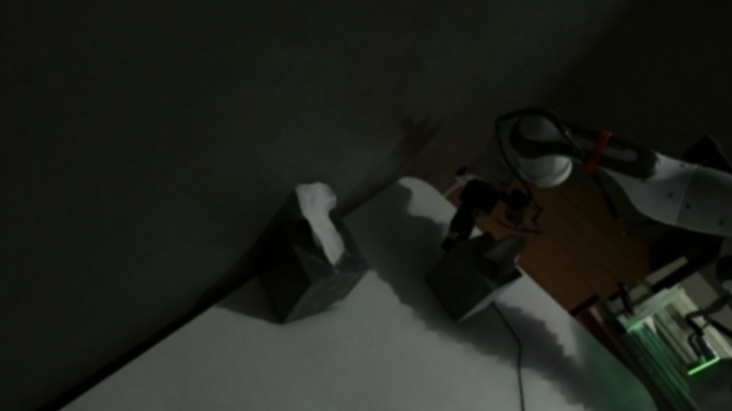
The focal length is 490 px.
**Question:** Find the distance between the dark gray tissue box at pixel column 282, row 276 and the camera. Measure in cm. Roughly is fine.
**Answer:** It's roughly 75cm from the lens.

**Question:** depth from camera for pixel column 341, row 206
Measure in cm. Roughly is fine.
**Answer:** Roughly 98cm.

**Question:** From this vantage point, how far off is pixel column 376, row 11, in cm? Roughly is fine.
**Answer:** Somewhere near 48cm.

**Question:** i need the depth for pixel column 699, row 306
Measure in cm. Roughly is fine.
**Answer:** 146cm, roughly.

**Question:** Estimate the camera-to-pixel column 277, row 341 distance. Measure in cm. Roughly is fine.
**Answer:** 75cm, roughly.

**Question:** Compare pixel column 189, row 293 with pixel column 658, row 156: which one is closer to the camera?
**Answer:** Pixel column 189, row 293 is closest.

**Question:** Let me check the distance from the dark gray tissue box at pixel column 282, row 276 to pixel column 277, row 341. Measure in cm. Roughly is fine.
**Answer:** Close to 10cm.

